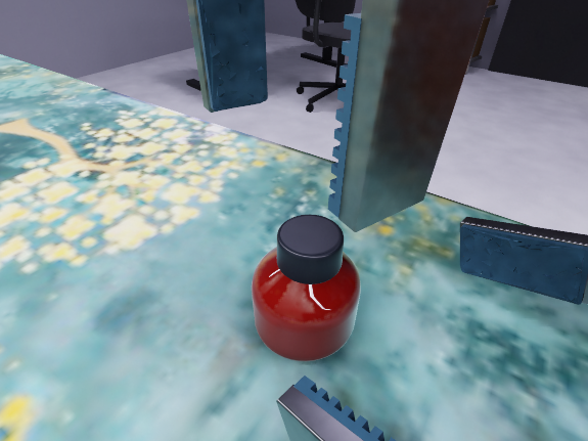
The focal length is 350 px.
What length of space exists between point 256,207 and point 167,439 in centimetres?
13.7

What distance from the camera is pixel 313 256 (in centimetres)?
12.3

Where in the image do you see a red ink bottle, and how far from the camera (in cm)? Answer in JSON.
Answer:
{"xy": [314, 332], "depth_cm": 13.2}

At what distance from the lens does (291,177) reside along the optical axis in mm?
259

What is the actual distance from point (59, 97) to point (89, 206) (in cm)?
22.1

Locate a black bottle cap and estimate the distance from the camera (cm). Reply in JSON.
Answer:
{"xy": [310, 236], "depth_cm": 13.1}

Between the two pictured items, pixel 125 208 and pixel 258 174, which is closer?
pixel 125 208

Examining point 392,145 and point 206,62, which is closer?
point 392,145

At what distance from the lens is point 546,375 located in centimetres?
14.3

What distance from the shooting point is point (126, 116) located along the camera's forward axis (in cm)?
34.2

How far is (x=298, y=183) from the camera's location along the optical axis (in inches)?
9.95

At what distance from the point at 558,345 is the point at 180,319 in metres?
0.170

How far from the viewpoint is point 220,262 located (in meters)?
0.193

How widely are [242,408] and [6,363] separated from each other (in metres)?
0.099

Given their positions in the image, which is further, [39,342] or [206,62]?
[39,342]

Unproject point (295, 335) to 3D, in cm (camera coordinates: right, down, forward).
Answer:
(0.1, 4.3, 13.4)

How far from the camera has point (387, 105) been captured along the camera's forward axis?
6.0 cm

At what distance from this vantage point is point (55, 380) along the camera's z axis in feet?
0.467

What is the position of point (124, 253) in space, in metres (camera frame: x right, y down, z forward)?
(-0.093, 0.018, 0.198)
